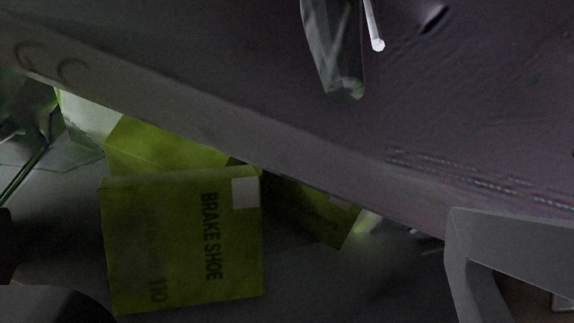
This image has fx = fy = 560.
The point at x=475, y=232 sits 108 mm from the camera.
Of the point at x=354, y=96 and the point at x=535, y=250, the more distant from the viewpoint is the point at x=354, y=96.
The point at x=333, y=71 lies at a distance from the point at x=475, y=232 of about 96 mm.
